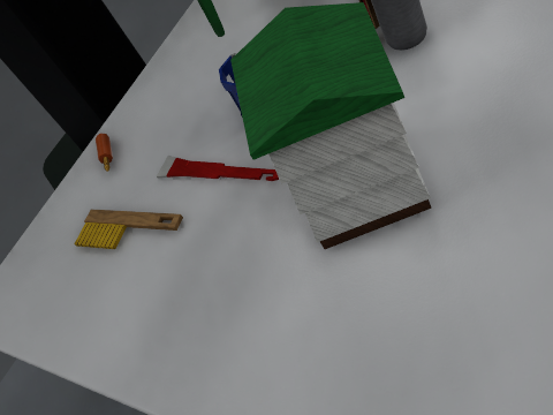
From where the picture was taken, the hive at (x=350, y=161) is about 55.3 cm away.
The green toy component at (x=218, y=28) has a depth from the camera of 71.7 cm.
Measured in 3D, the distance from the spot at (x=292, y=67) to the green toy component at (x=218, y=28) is 21.6 cm.
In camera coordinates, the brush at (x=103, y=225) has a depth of 74.0 cm.
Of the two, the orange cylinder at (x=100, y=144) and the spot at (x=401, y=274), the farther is the orange cylinder at (x=100, y=144).
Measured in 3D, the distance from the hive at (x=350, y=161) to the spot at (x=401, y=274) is 10.1 cm.
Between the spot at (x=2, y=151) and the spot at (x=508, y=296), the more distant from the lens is the spot at (x=2, y=151).
